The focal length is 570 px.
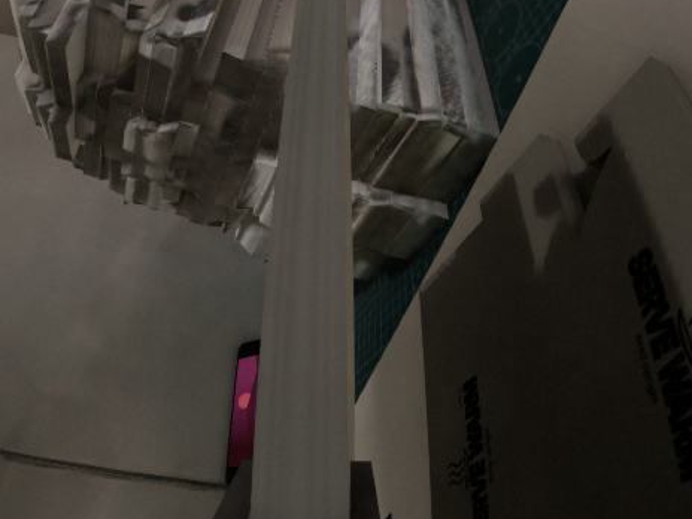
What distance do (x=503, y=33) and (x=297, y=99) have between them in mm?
291

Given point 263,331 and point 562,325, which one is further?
point 562,325

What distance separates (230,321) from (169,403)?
0.127 m

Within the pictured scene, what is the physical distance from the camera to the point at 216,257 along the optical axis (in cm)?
69.7

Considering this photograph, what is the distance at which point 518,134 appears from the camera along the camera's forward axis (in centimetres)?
27.3

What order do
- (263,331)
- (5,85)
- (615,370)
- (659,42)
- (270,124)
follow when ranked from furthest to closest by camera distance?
(5,85)
(270,124)
(659,42)
(615,370)
(263,331)

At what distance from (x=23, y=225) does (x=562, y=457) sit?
2.102ft

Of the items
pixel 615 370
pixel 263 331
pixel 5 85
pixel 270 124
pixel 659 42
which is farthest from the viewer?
pixel 5 85

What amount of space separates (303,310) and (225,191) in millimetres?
305

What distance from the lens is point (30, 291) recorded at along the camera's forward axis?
1.866ft

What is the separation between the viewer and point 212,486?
1.728 feet

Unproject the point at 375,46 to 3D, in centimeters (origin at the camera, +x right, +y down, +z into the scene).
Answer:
(1.7, -13.0, 33.2)

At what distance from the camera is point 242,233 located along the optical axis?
0.427 metres

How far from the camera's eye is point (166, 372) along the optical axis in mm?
587

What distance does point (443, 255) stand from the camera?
0.319 metres

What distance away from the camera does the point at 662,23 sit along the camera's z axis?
186mm

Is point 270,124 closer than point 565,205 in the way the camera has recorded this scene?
No

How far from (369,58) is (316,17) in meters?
0.210

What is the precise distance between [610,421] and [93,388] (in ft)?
1.717

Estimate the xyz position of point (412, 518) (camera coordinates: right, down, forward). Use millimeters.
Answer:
(34, 134, 273)

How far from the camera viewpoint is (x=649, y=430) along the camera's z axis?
0.143m

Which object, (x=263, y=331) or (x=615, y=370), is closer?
(x=263, y=331)

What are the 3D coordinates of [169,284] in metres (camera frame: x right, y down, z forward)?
(-0.208, 0.028, 0.648)
